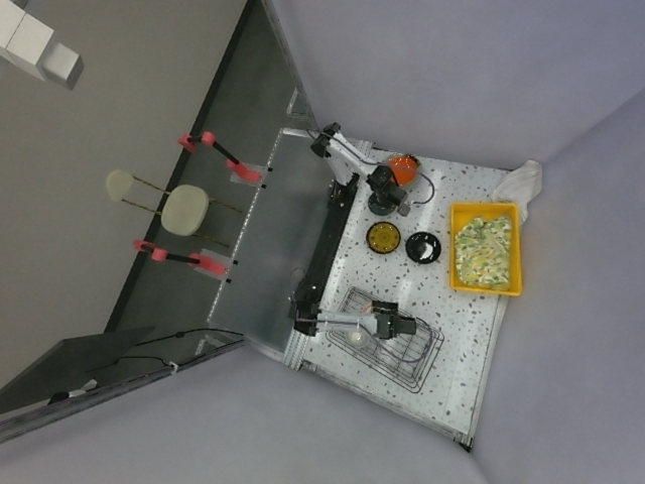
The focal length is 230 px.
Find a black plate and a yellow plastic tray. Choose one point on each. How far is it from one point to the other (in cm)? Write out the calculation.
Black plate: at (419, 243), depth ≈ 105.4 cm
Yellow plastic tray: at (464, 209), depth ≈ 102.5 cm
Gap across the image ≈ 24.0 cm
Depth gap = 105.4 - 102.5 = 2.9 cm
Distance = sqrt(gap across the image^2 + depth gap^2) = sqrt(24.0^2 + 2.9^2) = 24.2 cm
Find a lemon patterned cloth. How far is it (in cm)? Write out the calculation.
Location: (485, 244)
Edges: (483, 219), (483, 287)
Size in pixels = 287 - 219 = 68 px
Actual size ≈ 29.1 cm
Distance from the camera = focal length * actual size / size in pixels = 230 * 29.1 / 68 = 98.4 cm
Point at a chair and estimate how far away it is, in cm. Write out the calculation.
Location: (179, 208)
Edges: (165, 228), (175, 188)
Size in pixels = sqrt((175 - 165)^2 + (228 - 188)^2) = 41 px
Actual size ≈ 34.7 cm
Distance from the camera = focal length * actual size / size in pixels = 230 * 34.7 / 41 = 194.7 cm
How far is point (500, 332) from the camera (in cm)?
91.9
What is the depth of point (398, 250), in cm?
107.4
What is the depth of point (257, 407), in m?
0.729
